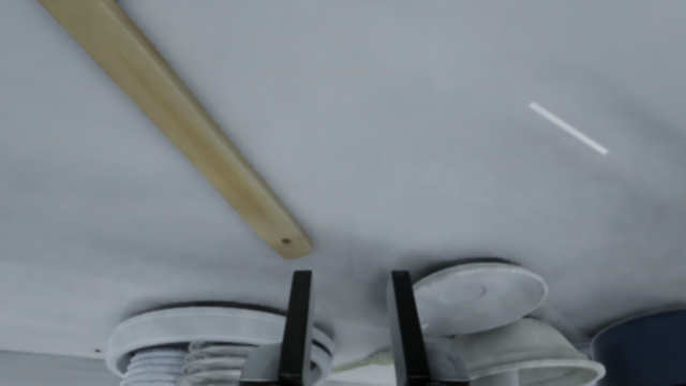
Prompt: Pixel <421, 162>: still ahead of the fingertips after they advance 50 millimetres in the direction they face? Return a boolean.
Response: True

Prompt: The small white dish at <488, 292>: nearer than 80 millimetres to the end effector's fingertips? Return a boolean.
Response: False

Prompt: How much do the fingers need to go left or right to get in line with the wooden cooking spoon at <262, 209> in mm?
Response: Left: 49 millimetres

